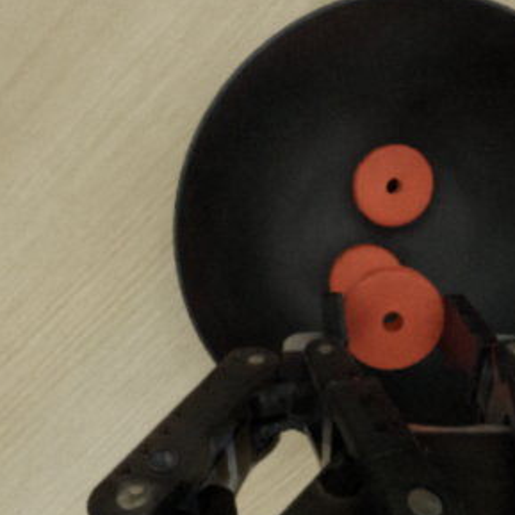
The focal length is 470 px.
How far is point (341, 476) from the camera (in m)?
0.086
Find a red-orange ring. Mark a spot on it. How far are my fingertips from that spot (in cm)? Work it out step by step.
Where the fingertips would meet: pixel (390, 316), depth ~ 17.2 cm
Red-orange ring: pixel (416, 332), depth ~ 16.6 cm
Forward = object depth - fingertip depth = 16.6 - 17.2 = -0.6 cm
Right of the fingertips ~ 0.9 cm
Down from the fingertips ~ 0.6 cm
Total distance = sqrt(forward**2 + right**2 + down**2) = sqrt((-0.6)**2 + 0.9**2 + 0.6**2) = 1.2 cm
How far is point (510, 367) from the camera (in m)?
0.117
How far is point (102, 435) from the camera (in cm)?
26.8
